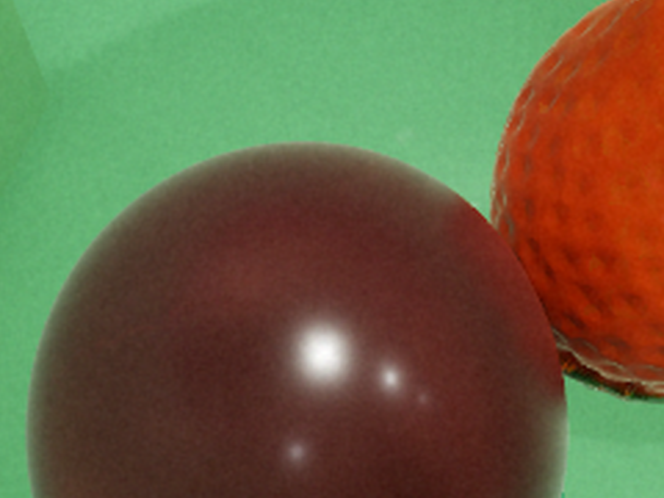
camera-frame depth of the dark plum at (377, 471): 107mm
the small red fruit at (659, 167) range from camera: 128mm
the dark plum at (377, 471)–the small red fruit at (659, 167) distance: 44mm
